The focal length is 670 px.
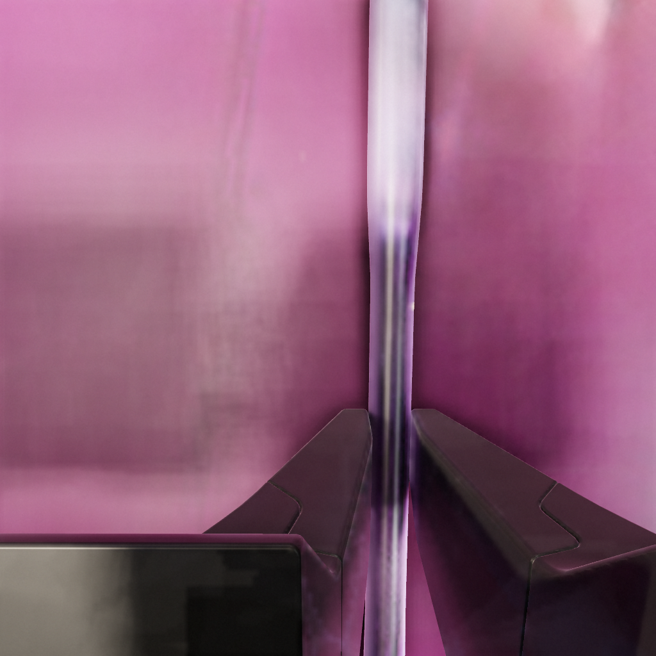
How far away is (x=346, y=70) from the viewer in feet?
0.334

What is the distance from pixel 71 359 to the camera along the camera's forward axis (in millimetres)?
110

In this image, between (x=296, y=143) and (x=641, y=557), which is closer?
(x=641, y=557)

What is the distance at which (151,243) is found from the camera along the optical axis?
0.107 metres

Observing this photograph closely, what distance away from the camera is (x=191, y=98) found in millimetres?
103

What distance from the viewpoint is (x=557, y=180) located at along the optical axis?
10.4 centimetres

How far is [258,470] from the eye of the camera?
0.113 meters

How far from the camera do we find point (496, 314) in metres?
0.108

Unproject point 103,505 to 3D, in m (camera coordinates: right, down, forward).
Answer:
(-0.038, 0.030, 0.115)

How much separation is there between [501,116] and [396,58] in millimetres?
20

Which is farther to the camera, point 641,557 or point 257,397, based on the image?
point 257,397

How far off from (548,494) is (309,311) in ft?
0.162

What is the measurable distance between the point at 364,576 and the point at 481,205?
0.058m

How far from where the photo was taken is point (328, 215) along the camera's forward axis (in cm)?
10.6

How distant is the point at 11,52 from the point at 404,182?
0.063 metres

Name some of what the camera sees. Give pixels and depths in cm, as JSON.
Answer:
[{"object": "pen", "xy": [391, 186], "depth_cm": 9.7}]

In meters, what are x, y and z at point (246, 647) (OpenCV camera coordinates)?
(-0.005, 0.018, 0.037)
